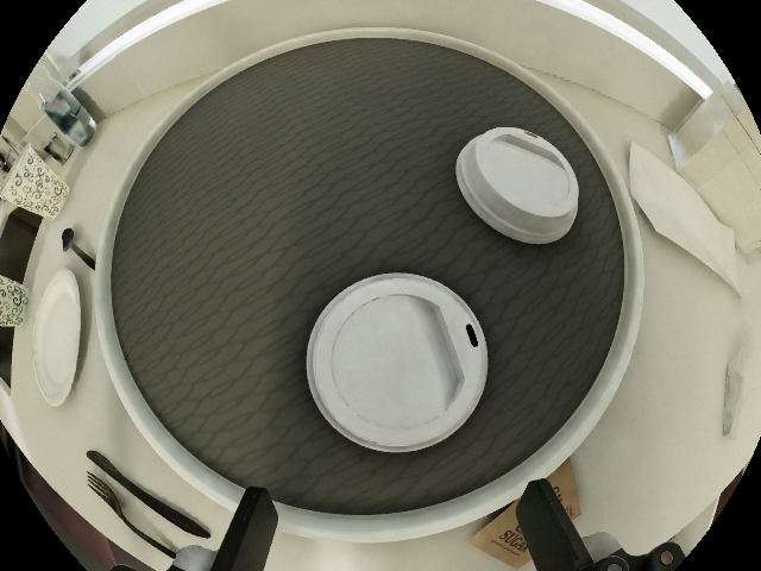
(1) How far must the end effector move forward until its tips are level with pixel (620,278)? Answer in inches. A rough figure will do.
Solution: 3 inches
(2) How far must the end effector move forward until its tips are level with the flat white paper at (664,194)? Answer in inches. A rough figure will do.
Solution: 6 inches
(3) How far past the fingertips, in the pointing direction, is the white plate at (64,326)? Answer in inches. A rough figure will do.
Solution: 3 inches
(4) what's the side-to-side gap from the fingers to the white plate at (64,326)
Answer in inches. A rough figure will do.
Solution: 14 inches to the left
(5) how to center the jaws on the black plastic knife at (176,516)? left or right, up or down, how much
Answer in inches. A rough figure will do.
Solution: 6 inches to the left, 4 inches down
(6) How far ahead, along the approach direction, is pixel (431,69) from the gripper fingers? Answer in inches. A rough figure will do.
Solution: 7 inches
(7) How far are the tips of the gripper jaws from pixel (148,405)? Answer in inches. A rough figure will do.
Solution: 6 inches
